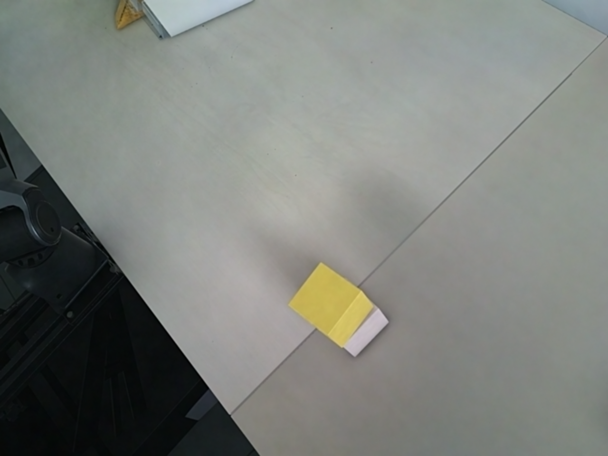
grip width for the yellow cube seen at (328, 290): 8.2 centimetres
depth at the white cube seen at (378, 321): 75.3 centimetres
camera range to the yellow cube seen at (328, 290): 69.0 centimetres
